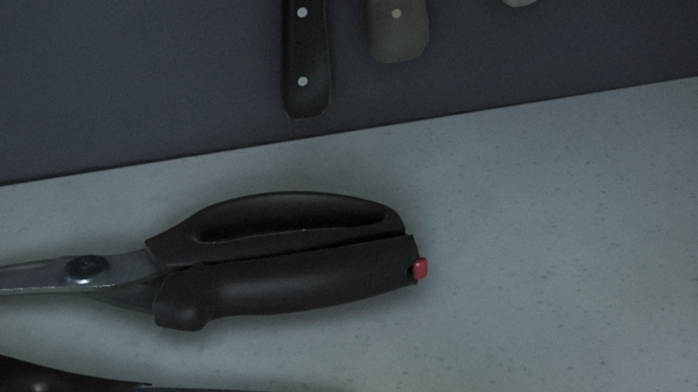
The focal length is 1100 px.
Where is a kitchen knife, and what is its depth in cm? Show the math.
Location: (313, 65)
Endpoints: (279, 49), (328, 49)
Span in the image = 328 − 279 = 49 px
True span ≈ 2.3 cm
Distance from the camera = focal length × true span / span in the image = 1100 × 2.3 / 49 = 51.6 cm
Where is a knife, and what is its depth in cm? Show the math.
Location: (399, 13)
Endpoints: (362, 21), (427, 17)
Span in the image = √((427 − 362)² + (21 − 17)²) = 65 px
True span ≈ 3.1 cm
Distance from the camera = focal length × true span / span in the image = 1100 × 3.1 / 65 = 52.5 cm
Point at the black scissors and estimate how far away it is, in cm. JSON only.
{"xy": [375, 257], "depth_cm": 44.1}
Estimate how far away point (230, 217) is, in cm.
48.6
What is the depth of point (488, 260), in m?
0.478
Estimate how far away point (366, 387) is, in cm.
41.4
